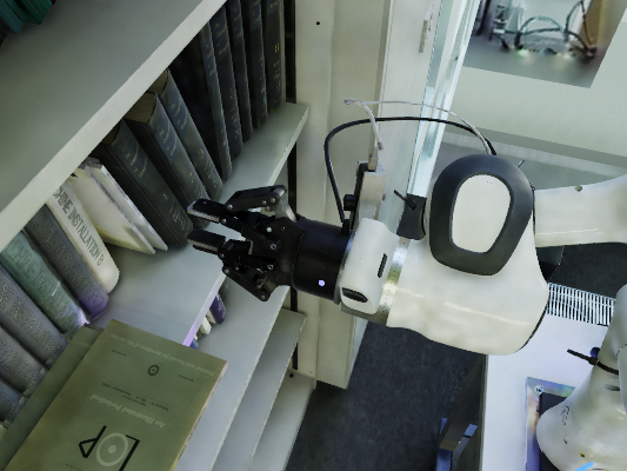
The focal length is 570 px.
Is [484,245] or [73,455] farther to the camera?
[73,455]

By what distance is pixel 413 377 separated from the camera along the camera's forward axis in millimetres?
2031

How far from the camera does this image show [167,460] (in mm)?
599

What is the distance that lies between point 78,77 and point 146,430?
0.377 m

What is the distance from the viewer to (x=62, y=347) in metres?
0.709

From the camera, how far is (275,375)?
59.57 inches

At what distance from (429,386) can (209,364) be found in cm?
148.4

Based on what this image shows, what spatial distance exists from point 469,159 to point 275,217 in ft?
0.622

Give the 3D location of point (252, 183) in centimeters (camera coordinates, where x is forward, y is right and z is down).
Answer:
(95.1, -10.3, -8.8)

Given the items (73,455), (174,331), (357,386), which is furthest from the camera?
(357,386)

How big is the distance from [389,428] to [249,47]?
1.420 m

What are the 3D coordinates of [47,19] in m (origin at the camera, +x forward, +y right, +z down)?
(0.549, -0.262, -0.212)

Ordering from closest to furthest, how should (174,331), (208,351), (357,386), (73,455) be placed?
(73,455) < (174,331) < (208,351) < (357,386)

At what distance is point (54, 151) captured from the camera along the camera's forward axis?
1.380 feet

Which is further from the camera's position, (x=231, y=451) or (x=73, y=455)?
(x=231, y=451)

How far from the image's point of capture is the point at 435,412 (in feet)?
6.390

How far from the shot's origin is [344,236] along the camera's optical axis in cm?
54.7

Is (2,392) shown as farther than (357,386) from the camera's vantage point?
No

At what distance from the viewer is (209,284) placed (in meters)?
0.815

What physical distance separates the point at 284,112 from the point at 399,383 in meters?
1.258

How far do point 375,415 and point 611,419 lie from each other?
3.650ft

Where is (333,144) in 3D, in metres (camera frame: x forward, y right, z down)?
(1.188, 0.041, -0.190)

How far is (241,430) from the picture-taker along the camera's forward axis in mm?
1414
